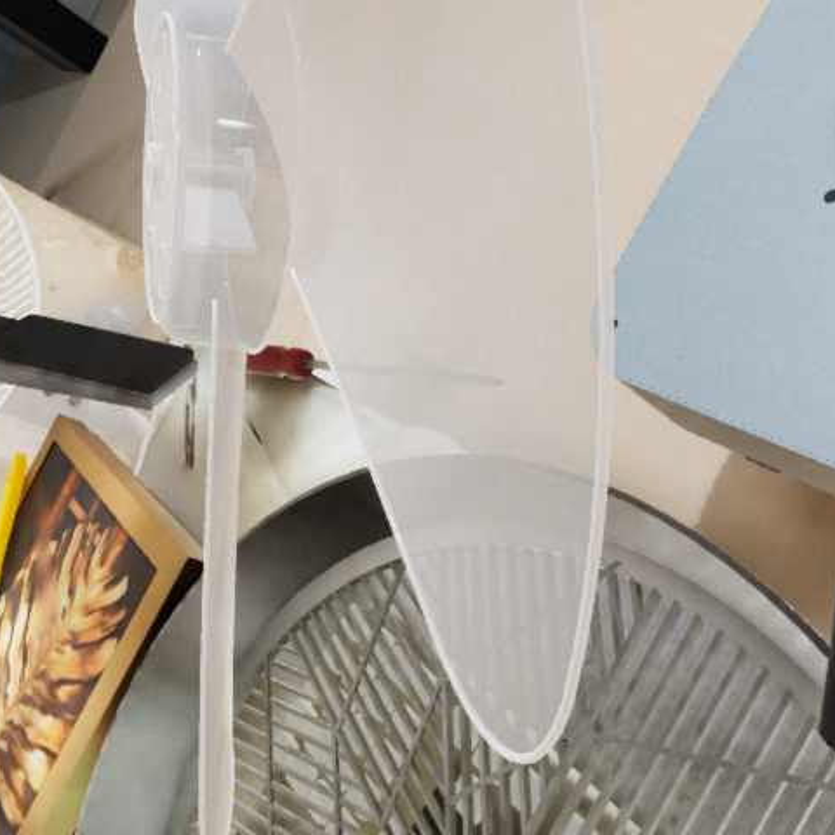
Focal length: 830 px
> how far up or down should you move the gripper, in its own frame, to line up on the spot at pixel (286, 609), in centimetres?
16.0 centimetres down
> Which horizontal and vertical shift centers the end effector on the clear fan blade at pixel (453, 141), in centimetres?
0.6 centimetres right / 4.7 centimetres up
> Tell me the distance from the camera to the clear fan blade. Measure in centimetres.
roughly 9.0 centimetres
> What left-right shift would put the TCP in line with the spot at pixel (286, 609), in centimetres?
2.3 centimetres left
